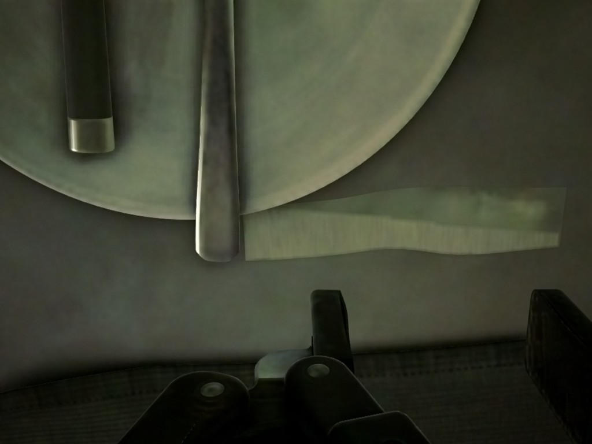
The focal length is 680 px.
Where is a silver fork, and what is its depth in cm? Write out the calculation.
Location: (217, 78)
Edges: (199, 130), (236, 130)
Size in pixels = 236 - 199 = 37 px
Physical size ≈ 1.2 cm
Depth = focal length * physical size / size in pixels = 680 * 1.2 / 37 = 22.1 cm
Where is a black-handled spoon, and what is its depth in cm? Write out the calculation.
Location: (83, 55)
Edges: (65, 77), (109, 74)
Size in pixels = sqrt((109 - 65)^2 + (77 - 74)^2) = 44 px
Physical size ≈ 1.4 cm
Depth = focal length * physical size / size in pixels = 680 * 1.4 / 44 = 21.6 cm
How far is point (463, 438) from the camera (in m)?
0.311
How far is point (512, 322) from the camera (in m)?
0.291
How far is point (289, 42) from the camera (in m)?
0.232
